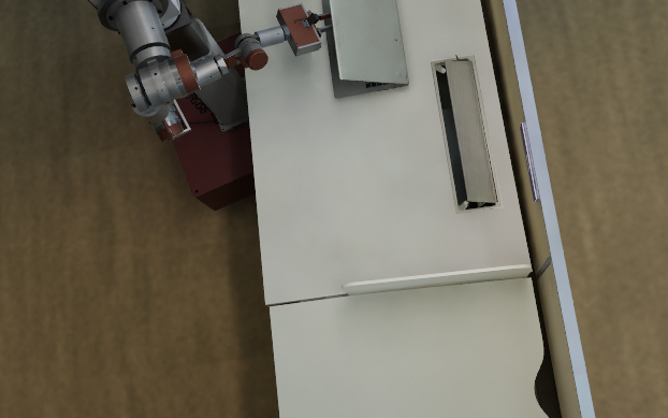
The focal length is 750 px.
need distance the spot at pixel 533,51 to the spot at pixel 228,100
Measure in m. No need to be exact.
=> 1.3 meters
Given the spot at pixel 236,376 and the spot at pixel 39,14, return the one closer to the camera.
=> the spot at pixel 236,376
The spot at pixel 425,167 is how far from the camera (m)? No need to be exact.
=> 2.4 meters
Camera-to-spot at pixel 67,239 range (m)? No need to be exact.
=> 3.3 meters
